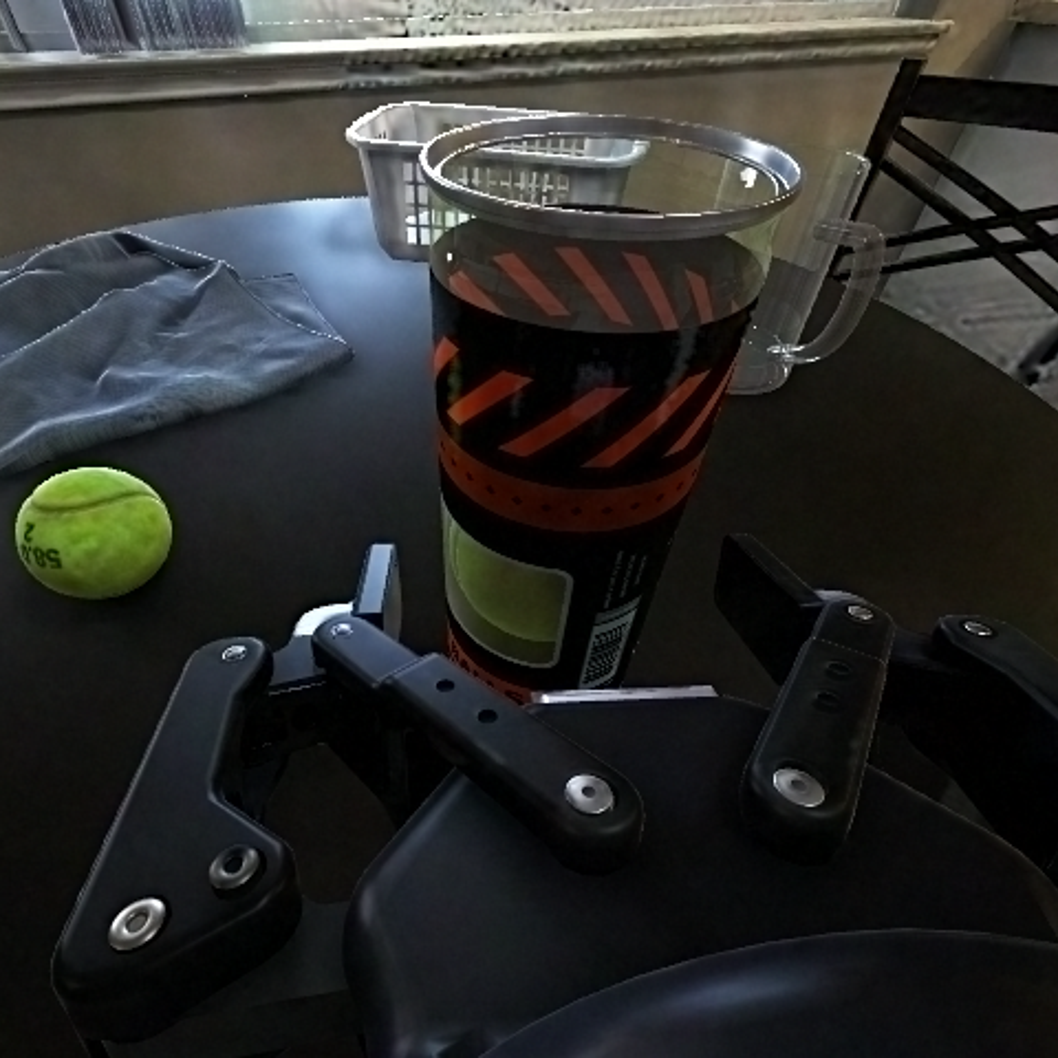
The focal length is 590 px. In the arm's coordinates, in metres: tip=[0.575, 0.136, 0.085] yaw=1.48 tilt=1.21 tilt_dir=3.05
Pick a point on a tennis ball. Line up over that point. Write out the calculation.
Tennis ball: pixel (113, 512)
Going straight down, the gripper lands at: (540, 639)
Error right in the image: about -0.189 m
Error up in the image: about 0.092 m
Image right, in the arm's axes = (cos(yaw), sin(yaw)) = (cos(1.48), sin(1.48)) = (0.091, 0.996)
Image up, in the arm's axes = (-sin(yaw), cos(yaw)) = (-0.996, 0.091)
Move = error right * image right + error up * image up = -0.189 * (0.091, 0.996) + 0.092 * (-0.996, 0.091) = (-0.109, -0.180) m
New position = tip + move = (0.575, 0.136) + (-0.109, -0.180) = (0.466, -0.044) m
Distance to move = sqrt((-0.109)^2 + (-0.180)^2) = 0.210 m
Lined up before moving (within 0.02 m)? 0.210 >= 0.02, so no
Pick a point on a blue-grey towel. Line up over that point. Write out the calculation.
Blue-grey towel: pixel (219, 349)
Going straight down, the gripper lands at: (540, 639)
Error right in the image: about -0.215 m
Error up in the image: about 0.327 m
Image right, in the arm's axes = (cos(yaw), sin(yaw)) = (cos(1.48), sin(1.48)) = (0.091, 0.996)
Image up, in the arm's axes = (-sin(yaw), cos(yaw)) = (-0.996, 0.091)
Move = error right * image right + error up * image up = -0.215 * (0.091, 0.996) + 0.327 * (-0.996, 0.091) = (-0.345, -0.184) m
New position = tip + move = (0.575, 0.136) + (-0.345, -0.184) = (0.230, -0.048) m
Distance to move = sqrt((-0.345)^2 + (-0.184)^2) = 0.391 m
Lined up before moving (within 0.02 m)? 0.391 >= 0.02, so no
